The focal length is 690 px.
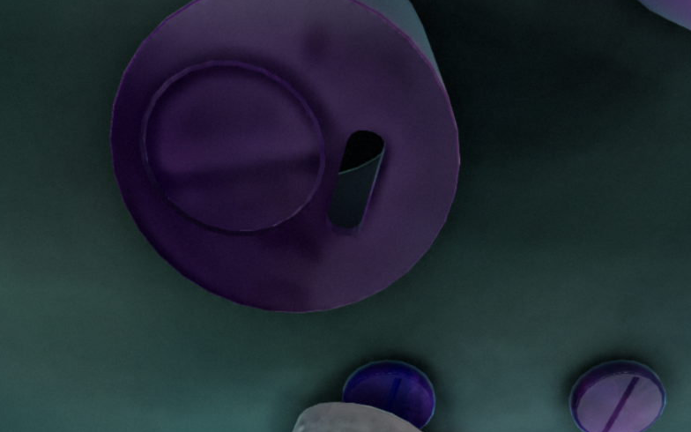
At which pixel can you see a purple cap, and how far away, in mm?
(229,63), 52 mm

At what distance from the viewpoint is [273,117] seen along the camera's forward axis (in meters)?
0.053

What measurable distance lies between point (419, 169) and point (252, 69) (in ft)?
0.049

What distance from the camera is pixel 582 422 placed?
0.098 metres

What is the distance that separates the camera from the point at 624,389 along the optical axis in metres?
0.095

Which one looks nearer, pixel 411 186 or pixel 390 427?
pixel 411 186

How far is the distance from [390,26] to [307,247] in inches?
0.75

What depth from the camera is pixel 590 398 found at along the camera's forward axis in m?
0.096

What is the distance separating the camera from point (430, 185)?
0.180 ft

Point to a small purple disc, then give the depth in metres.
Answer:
(621,405), 0.096 metres

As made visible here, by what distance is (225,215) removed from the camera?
5.7 centimetres

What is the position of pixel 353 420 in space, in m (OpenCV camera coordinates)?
(0.001, 0.027, 0.090)

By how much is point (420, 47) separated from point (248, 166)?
0.053ft

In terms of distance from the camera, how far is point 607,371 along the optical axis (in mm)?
95

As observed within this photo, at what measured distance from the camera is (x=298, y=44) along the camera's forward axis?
0.167 feet

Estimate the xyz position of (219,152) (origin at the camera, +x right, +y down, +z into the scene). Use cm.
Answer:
(-1.0, -0.5, 5.5)

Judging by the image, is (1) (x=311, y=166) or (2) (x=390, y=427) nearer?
(1) (x=311, y=166)

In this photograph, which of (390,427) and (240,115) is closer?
(240,115)
